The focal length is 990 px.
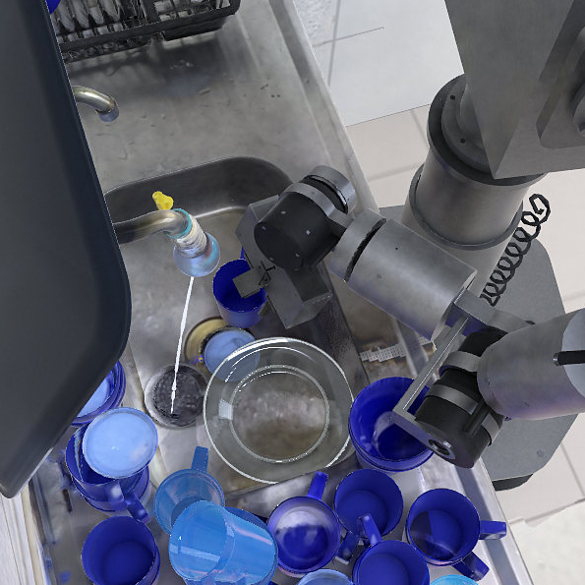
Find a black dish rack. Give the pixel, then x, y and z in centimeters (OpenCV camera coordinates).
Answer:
(175, 27), at (-16.5, -37.5, 139.4)

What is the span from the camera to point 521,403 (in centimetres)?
83.9

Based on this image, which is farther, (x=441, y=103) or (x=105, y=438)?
(x=441, y=103)

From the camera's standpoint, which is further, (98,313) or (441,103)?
(441,103)

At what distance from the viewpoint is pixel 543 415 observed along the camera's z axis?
0.840 meters

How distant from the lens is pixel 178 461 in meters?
1.351

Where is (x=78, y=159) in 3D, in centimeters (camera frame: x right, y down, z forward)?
(-16.8, -10.4, 77.1)

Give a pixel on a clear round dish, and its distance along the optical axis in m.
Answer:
(294, 394), 1.392 m

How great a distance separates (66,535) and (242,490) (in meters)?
0.255

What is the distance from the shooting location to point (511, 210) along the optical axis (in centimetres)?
127.9

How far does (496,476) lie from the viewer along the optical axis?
5.816 ft

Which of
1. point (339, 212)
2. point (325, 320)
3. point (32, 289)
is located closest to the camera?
point (32, 289)

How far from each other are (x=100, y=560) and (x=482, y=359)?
1.716ft

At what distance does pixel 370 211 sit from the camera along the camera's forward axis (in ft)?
3.356

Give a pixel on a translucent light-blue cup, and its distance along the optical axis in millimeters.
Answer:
(200, 535), 1045 millimeters

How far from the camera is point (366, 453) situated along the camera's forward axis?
111.0 cm

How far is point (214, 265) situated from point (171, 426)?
0.435 m

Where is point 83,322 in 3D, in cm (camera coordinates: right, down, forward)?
(-15.8, 2.3, 74.4)

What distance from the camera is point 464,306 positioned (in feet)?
3.216

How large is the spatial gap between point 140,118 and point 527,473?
0.932 metres
